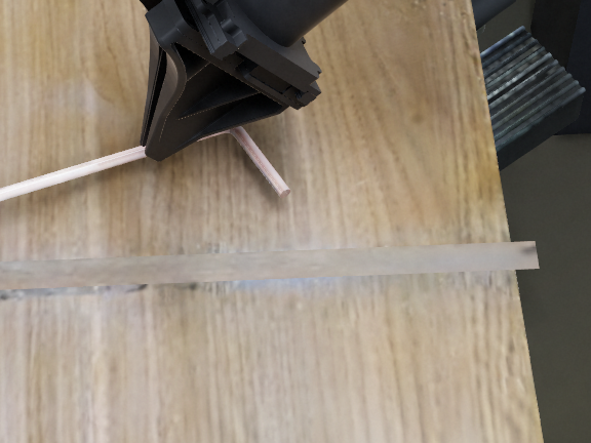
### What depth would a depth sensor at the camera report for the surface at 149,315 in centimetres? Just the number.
106.6

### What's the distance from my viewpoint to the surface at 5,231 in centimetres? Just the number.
109.1

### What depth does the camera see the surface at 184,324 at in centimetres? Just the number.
106.4

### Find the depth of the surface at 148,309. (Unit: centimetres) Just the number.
106.8

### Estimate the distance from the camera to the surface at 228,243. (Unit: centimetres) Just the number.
109.1

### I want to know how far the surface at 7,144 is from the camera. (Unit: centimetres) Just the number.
112.1

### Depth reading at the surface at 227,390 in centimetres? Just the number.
104.4

